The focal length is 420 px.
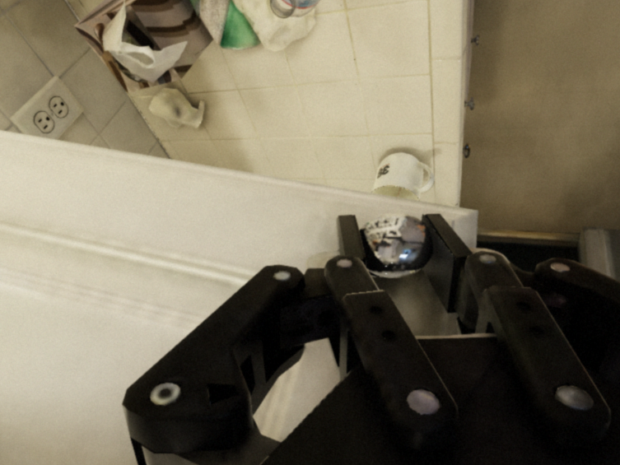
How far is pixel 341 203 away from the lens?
195mm

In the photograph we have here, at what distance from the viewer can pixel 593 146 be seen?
5.492 feet

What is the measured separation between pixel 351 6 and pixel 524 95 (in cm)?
126.0

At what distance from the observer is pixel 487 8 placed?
4.544 feet

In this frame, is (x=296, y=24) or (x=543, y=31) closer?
(x=296, y=24)

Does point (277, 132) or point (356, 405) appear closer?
point (356, 405)

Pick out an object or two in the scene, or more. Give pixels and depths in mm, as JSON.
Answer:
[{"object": "crumpled tissue", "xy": [170, 102], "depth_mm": 794}, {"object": "white tissue", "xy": [162, 61], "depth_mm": 526}]

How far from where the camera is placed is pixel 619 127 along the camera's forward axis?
158.3 centimetres

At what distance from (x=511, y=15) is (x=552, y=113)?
0.435 metres

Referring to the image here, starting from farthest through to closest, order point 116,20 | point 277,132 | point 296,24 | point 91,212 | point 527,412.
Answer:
point 277,132, point 296,24, point 116,20, point 91,212, point 527,412

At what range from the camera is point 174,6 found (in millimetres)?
598

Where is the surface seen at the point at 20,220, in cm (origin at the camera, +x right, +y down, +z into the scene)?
(-13.5, -0.5, 19.7)

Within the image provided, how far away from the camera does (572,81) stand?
1498 millimetres

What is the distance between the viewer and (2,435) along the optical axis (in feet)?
0.461

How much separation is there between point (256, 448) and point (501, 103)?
71.27 inches

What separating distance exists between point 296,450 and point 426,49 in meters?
0.638

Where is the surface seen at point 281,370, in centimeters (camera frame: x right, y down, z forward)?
(-0.8, 3.9, 11.9)

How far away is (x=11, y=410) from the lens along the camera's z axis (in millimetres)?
145
